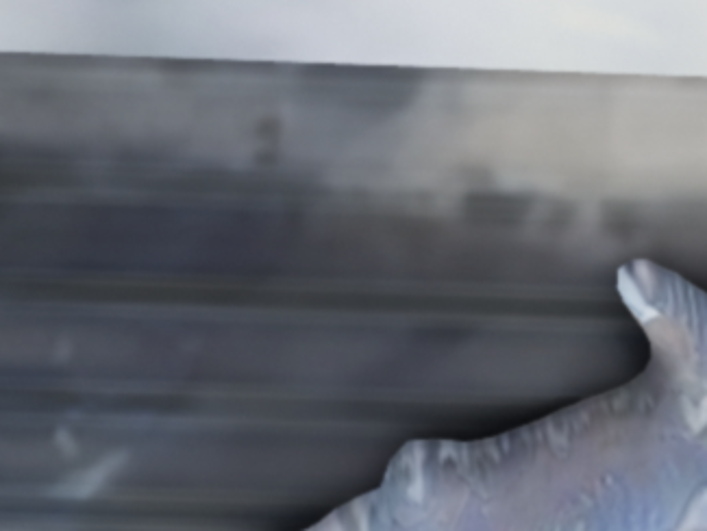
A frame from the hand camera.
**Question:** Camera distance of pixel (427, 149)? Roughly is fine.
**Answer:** 21 centimetres

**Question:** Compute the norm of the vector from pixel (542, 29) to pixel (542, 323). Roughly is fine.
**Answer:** 5 centimetres

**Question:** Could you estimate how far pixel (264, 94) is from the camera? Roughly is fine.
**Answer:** 21 centimetres

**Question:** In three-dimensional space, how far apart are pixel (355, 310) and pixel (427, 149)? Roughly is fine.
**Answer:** 3 centimetres

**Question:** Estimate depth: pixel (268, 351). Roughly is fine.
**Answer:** 21 centimetres

